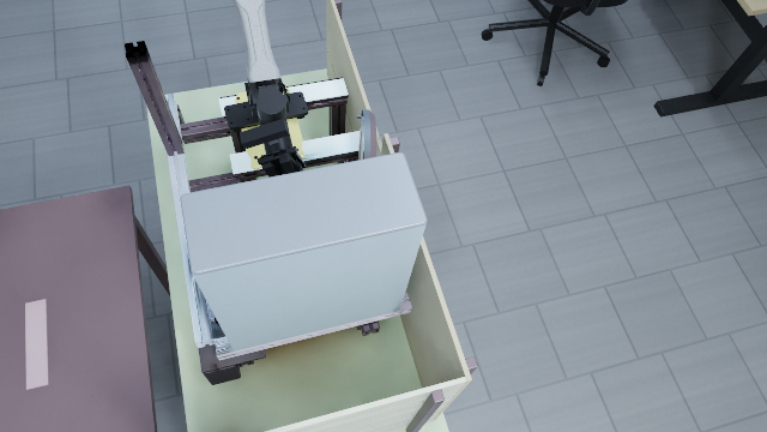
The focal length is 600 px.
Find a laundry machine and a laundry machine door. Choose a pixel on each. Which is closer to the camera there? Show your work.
Laundry machine: at (314, 261), depth ≈ 98.8 cm
Laundry machine door: at (368, 126), depth ≈ 122.5 cm
Depths: 98.8 < 122.5
Closer to the camera: laundry machine
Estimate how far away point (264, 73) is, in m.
1.234
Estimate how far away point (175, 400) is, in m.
2.095
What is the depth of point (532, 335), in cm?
230.7
